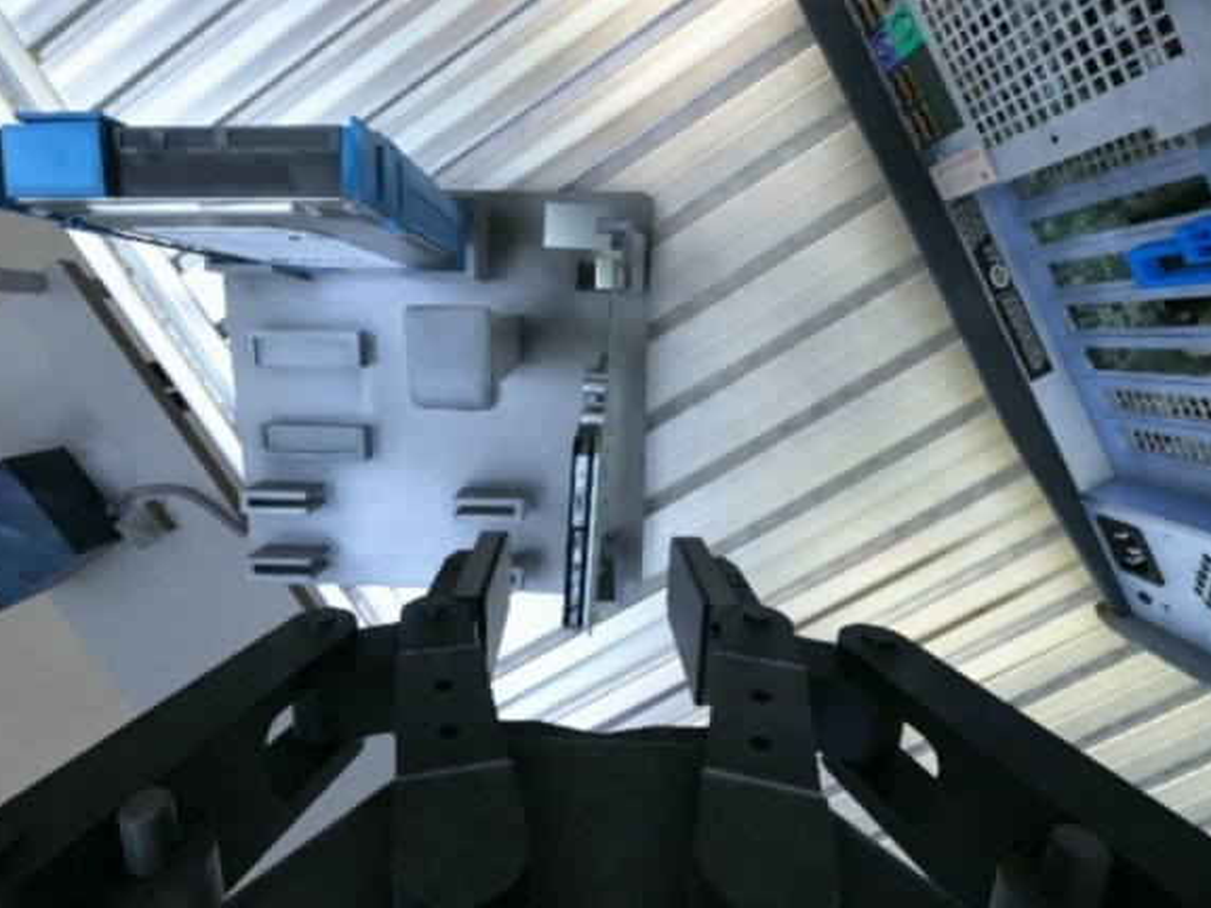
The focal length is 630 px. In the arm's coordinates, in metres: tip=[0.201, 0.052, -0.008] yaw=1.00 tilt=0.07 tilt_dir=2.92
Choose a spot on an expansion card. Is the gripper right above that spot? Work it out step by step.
Expansion card: at (584, 519)
Going straight down, the gripper lands at: (591, 492)
Gap right in the image ≈ -0.002 m
Gap up in the image ≈ -0.011 m
Image right, in the arm's axes = (cos(yaw), sin(yaw)) = (cos(1.00), sin(1.00)) = (0.540, 0.841)
Image up, in the arm's axes = (-sin(yaw), cos(yaw)) = (-0.841, 0.540)
Move = gap right × image right + gap up × image up = -0.002 × (0.540, 0.841) + (-0.011) × (-0.841, 0.540) = (0.008, -0.008) m
New position = tip + move = (0.201, 0.052) + (0.008, -0.008) = (0.209, 0.044) m
Distance to move = √(0.008² + (-0.008)²) = 0.011 m
Lined up (within 0.02 m)? 0.011 < 0.02, so yes
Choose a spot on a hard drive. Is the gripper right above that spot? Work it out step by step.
Hard drive: at (228, 207)
Going straight down, the gripper lands at: (591, 492)
Gap right in the image ≈ -0.099 m
Gap up in the image ≈ 0.089 m
Image right, in the arm's axes = (cos(yaw), sin(yaw)) = (cos(1.00), sin(1.00)) = (0.540, 0.841)
Image up, in the arm's axes = (-sin(yaw), cos(yaw)) = (-0.841, 0.540)
Move = gap right × image right + gap up × image up = -0.099 × (0.540, 0.841) + 0.089 × (-0.841, 0.540) = (-0.128, -0.035) m
New position = tip + move = (0.201, 0.052) + (-0.128, -0.035) = (0.073, 0.017) m
Distance to move = √((-0.128)² + (-0.035)²) = 0.133 m
Lined up (within 0.02 m)? 0.133 ≥ 0.02, so no
